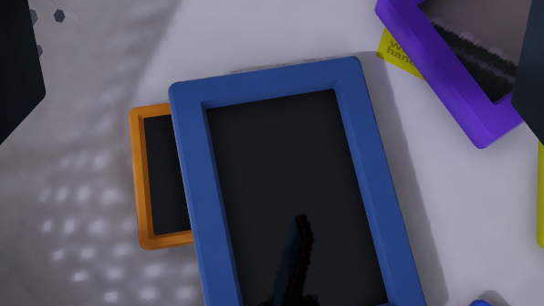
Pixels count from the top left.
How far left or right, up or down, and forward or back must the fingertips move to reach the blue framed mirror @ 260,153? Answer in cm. Move 0.9 centimetres to the left, 6.9 centimetres down and 7.1 centimetres forward.
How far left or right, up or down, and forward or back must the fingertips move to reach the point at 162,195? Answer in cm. Move 4.4 centimetres to the left, 8.5 centimetres down and 6.9 centimetres forward.
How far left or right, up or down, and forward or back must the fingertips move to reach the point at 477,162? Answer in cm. Move 7.2 centimetres to the right, 8.0 centimetres down and 8.5 centimetres forward.
